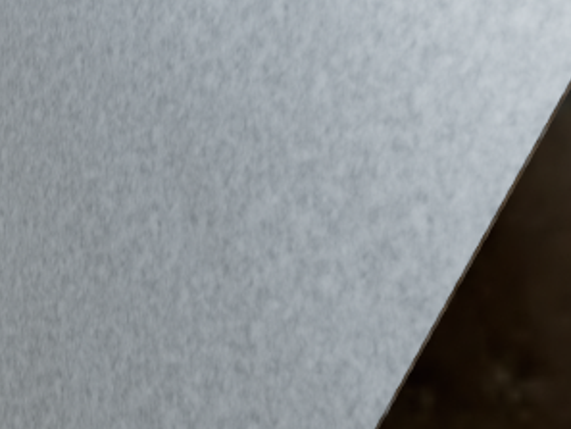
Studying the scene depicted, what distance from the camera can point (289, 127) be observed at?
221 millimetres

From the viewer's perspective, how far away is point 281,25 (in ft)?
0.742

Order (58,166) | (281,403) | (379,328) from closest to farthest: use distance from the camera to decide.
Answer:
(379,328)
(281,403)
(58,166)

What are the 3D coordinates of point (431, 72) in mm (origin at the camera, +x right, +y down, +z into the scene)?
(26, -25, 190)

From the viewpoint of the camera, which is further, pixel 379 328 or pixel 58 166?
pixel 58 166

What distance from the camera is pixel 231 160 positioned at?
9.30 inches

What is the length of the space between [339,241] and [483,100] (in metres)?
0.042

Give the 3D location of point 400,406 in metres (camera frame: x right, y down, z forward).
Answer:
(0.029, 0.048, 0.262)

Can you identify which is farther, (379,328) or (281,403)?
(281,403)

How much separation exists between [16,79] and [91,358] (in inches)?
3.92

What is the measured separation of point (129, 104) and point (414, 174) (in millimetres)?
106

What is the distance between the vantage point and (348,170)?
205mm

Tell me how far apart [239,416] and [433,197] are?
0.232 ft

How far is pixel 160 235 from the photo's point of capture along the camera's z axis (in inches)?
10.12

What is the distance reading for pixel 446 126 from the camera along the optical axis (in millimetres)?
186

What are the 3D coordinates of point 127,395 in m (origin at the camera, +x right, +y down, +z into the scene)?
(-0.039, 0.045, 0.263)

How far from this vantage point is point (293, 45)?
222mm

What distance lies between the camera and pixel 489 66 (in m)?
0.179

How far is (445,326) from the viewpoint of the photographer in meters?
0.253

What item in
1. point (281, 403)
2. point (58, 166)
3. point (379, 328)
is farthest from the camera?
point (58, 166)

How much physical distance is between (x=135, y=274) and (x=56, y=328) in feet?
0.145

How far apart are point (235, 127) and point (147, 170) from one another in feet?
0.123

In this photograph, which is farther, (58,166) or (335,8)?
(58,166)
